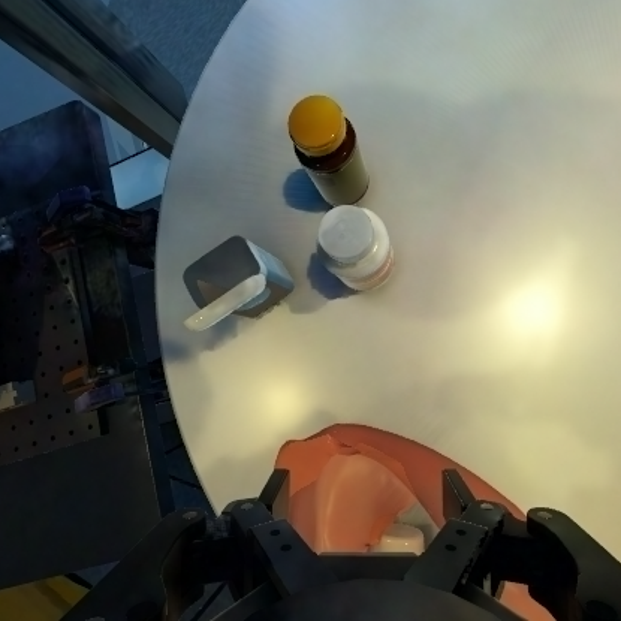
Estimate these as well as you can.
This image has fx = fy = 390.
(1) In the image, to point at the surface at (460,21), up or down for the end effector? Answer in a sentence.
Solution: It has to go up to point at the surface at (460,21).
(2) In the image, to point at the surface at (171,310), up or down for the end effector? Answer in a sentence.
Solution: It has to go up to point at the surface at (171,310).
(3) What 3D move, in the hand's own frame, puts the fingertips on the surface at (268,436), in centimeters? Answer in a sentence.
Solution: The TCP reaches the surface at (268,436) after a tool-frame translation of 8.8 cm to the left, 2.6 cm down and 16.7 cm forward.
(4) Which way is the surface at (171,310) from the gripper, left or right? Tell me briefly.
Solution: From what I can see, left.
